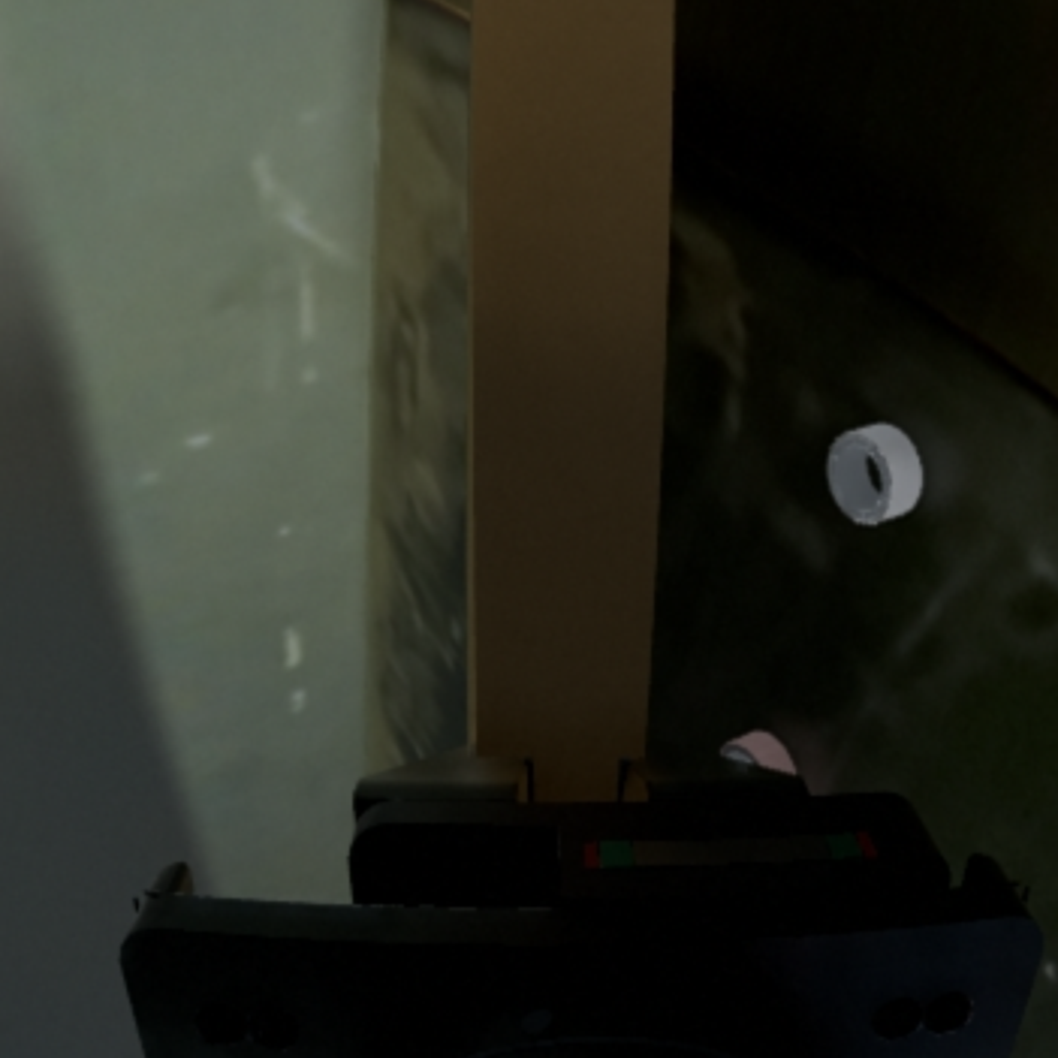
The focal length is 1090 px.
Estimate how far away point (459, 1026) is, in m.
0.101
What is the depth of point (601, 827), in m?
0.122
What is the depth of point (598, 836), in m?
0.120
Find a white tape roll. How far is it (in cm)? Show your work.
Pixel: (875, 438)
Edges: (863, 428), (885, 518)
Apparent size = √((885 − 863)² + (518 − 428)²) = 93 px
Physical size ≈ 3.6 cm
Distance from the camera = focal length × physical size ÷ apparent size = 1090 × 3.6 ÷ 93 = 42.2 cm
